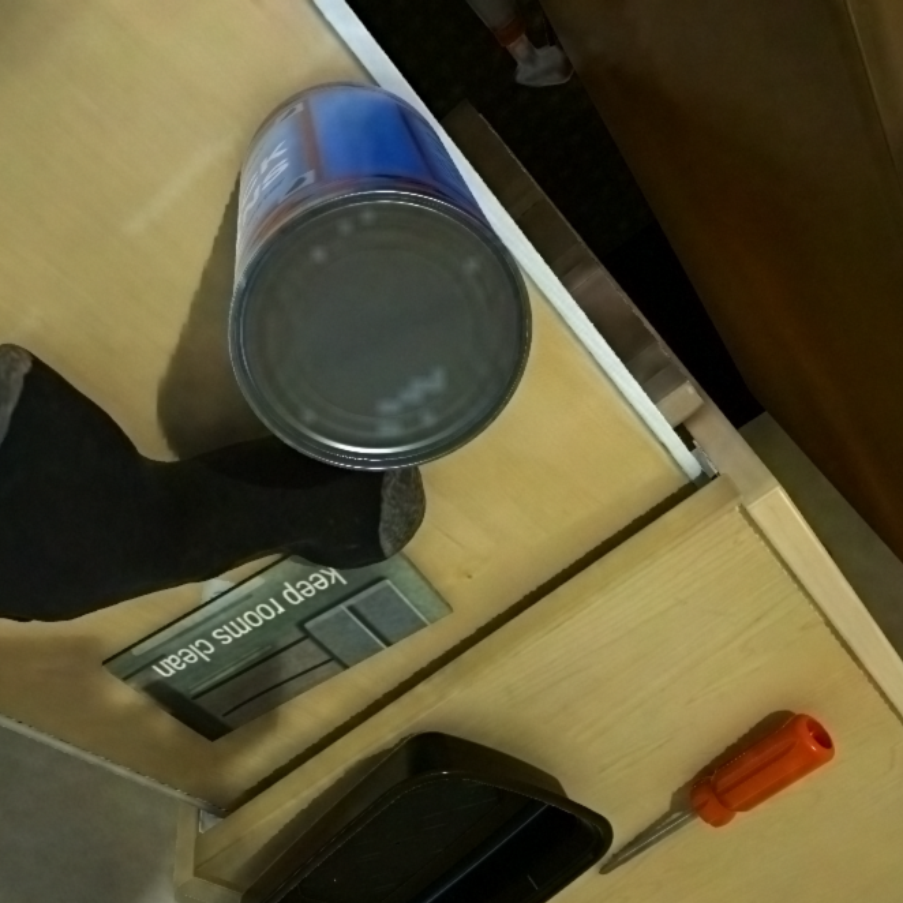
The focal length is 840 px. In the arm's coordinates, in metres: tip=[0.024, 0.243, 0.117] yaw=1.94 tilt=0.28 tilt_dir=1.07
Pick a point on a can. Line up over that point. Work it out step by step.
Can: pixel (400, 295)
Going straight down, the gripper lands at: (398, 364)
Offset right in the picture ≈ 0.002 m
Offset up in the picture ≈ 0.019 m
Picture right, in the arm's axes = (cos(yaw), sin(yaw)) = (cos(1.94), sin(1.94)) = (-0.361, 0.933)
Picture up, in the arm's axes = (-sin(yaw), cos(yaw)) = (-0.933, -0.361)
Move = offset right · picture right + offset up · picture up = 0.002 · (-0.361, 0.933) + 0.019 · (-0.933, -0.361) = (-0.018, -0.005) m
Target = tip + move = (0.024, 0.243) + (-0.018, -0.005) = (0.006, 0.238) m
Distance to move = √((-0.018)² + (-0.005)²) = 0.019 m
Lined up to begin with (within 0.02 m)? 0.019 < 0.02, so yes
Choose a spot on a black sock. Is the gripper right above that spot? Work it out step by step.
Black sock: pixel (21, 504)
Going straight down, the gripper lands at: (398, 364)
Offset right in the picture ≈ -0.122 m
Offset up in the picture ≈ -0.063 m
Picture right, in the arm's axes = (cos(yaw), sin(yaw)) = (cos(1.94), sin(1.94)) = (-0.361, 0.933)
Picture up, in the arm's axes = (-sin(yaw), cos(yaw)) = (-0.933, -0.361)
Move = offset right · picture right + offset up · picture up = -0.122 · (-0.361, 0.933) + (-0.063) · (-0.933, -0.361) = (0.103, -0.091) m
Target = tip + move = (0.024, 0.243) + (0.103, -0.091) = (0.127, 0.152) m
Distance to move = √(0.103² + (-0.091)²) = 0.137 m
Lined up (within 0.02 m)? 0.137 ≥ 0.02, so no
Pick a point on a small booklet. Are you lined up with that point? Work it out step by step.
Small booklet: pixel (317, 610)
Going straight down, the gripper lands at: (398, 364)
Offset right in the picture ≈ -0.037 m
Offset up in the picture ≈ -0.185 m
Picture right, in the arm's axes = (cos(yaw), sin(yaw)) = (cos(1.94), sin(1.94)) = (-0.361, 0.933)
Picture up, in the arm's axes = (-sin(yaw), cos(yaw)) = (-0.933, -0.361)
Move = offset right · picture right + offset up · picture up = -0.037 · (-0.361, 0.933) + (-0.185) · (-0.933, -0.361) = (0.186, 0.032) m
Target = tip + move = (0.024, 0.243) + (0.186, 0.032) = (0.210, 0.275) m
Distance to move = √(0.186² + 0.032²) = 0.189 m
Lined up (within 0.02 m)? 0.189 ≥ 0.02, so no
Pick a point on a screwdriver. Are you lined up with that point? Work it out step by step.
Screwdriver: pixel (737, 782)
Going straight down, the gripper lands at: (398, 364)
Offset right in the picture ≈ 0.185 m
Offset up in the picture ≈ -0.312 m
Picture right, in the arm's axes = (cos(yaw), sin(yaw)) = (cos(1.94), sin(1.94)) = (-0.361, 0.933)
Picture up, in the arm's axes = (-sin(yaw), cos(yaw)) = (-0.933, -0.361)
Move = offset right · picture right + offset up · picture up = 0.185 · (-0.361, 0.933) + (-0.312) · (-0.933, -0.361) = (0.224, 0.285) m
Target = tip + move = (0.024, 0.243) + (0.224, 0.285) = (0.248, 0.528) m
Distance to move = √(0.224² + 0.285²) = 0.362 m
Lined up (within 0.02 m)? 0.362 ≥ 0.02, so no
